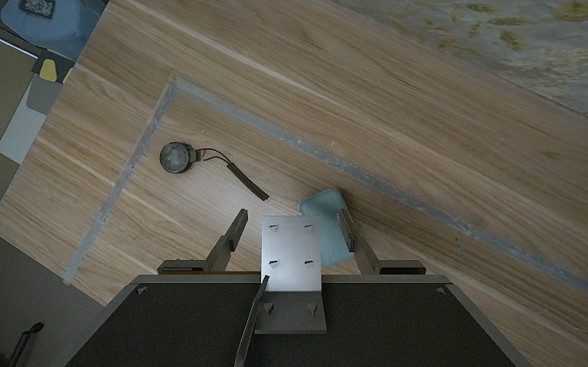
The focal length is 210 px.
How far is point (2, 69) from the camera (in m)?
1.081
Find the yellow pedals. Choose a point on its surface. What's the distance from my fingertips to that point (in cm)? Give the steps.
Where the fingertips would meet: at (292, 214), depth ≈ 21.7 cm
Yellow pedals: at (52, 71), depth ≈ 115.2 cm
Forward = object depth − fingertip depth = 115.2 − 21.7 = 93.5 cm
Right of the fingertips ≈ -131.8 cm
Down from the fingertips ≈ -64.4 cm
Distance = √(forward² + right² + down²) = √(93.5² + (-131.8)² + (-64.4)²) = 174.0 cm
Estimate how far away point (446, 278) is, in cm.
10.6
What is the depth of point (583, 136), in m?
0.358
